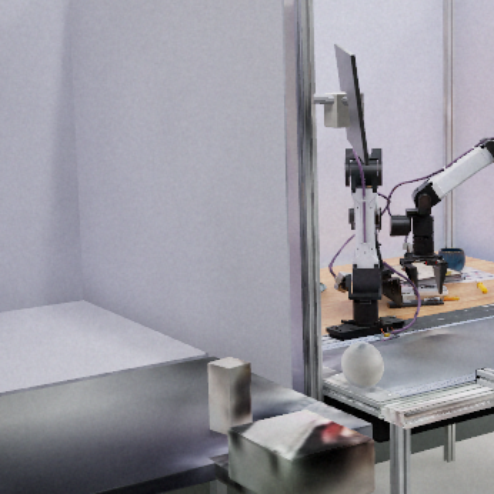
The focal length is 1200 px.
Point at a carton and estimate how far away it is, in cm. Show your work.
Position in the image: (232, 390)
Endpoints: (208, 396), (251, 395)
Size in pixels = √((251 − 208)² + (396 − 395)²) = 43 px
True size ≈ 7.9 cm
Distance = focal length × true size ÷ size in pixels = 1200 × 7.9 ÷ 43 = 220.5 cm
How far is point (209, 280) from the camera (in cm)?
275.3
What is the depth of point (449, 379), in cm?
254.9
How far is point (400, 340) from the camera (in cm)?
286.8
